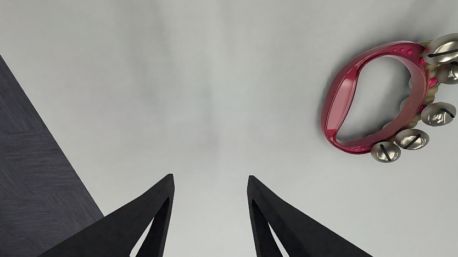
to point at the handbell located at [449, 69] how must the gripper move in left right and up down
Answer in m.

0.174 m to the right, 0.063 m up

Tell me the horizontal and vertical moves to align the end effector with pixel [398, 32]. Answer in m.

0.153 m to the right, 0.087 m up

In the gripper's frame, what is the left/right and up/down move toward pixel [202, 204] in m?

0.011 m to the left, 0.121 m down

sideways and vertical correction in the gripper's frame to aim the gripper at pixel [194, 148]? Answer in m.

0.019 m to the left, 0.027 m down

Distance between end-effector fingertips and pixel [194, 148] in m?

0.091 m

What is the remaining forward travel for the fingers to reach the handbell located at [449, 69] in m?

0.055 m

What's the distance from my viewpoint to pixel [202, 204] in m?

0.253 m

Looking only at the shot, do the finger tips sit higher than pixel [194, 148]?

no

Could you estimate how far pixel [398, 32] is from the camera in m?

0.145 m

